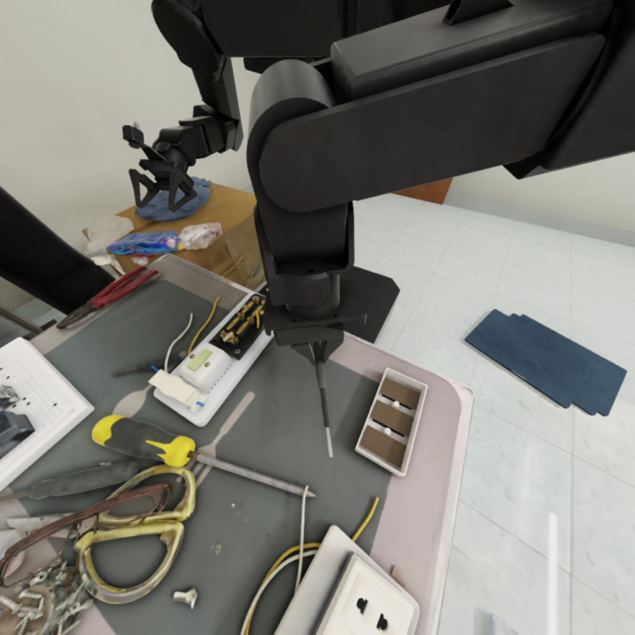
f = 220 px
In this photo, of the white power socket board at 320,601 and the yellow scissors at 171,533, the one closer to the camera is the white power socket board.
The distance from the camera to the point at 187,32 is 41.4 cm.
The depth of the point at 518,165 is 14.1 cm.
